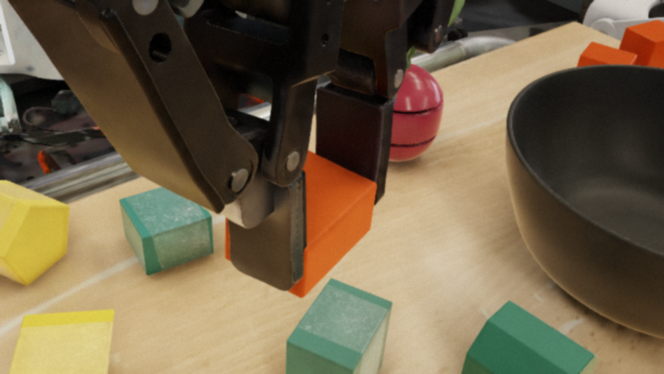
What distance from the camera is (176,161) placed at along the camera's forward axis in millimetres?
124

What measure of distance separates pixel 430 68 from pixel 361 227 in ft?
1.291

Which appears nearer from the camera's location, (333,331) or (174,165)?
(174,165)

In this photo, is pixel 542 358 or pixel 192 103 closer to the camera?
pixel 192 103

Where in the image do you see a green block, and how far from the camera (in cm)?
[187,228], 32.0 cm

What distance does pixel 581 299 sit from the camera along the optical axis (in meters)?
0.310

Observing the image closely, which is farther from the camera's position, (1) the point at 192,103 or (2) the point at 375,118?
(2) the point at 375,118

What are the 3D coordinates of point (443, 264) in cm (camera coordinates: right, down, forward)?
(5.5, 3.8, 34.4)

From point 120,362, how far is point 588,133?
0.911 ft

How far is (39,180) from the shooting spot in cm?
40.8

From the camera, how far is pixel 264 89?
15.3cm

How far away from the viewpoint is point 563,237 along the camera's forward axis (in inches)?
11.40

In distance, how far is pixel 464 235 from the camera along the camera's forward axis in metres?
0.363

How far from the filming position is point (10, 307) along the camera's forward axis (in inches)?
11.97

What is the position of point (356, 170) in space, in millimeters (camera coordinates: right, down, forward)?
(7, -5, 205)

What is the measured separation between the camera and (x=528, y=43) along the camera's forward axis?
1.828 ft

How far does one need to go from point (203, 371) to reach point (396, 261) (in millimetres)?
111

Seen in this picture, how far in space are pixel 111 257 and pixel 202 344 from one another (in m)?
0.072
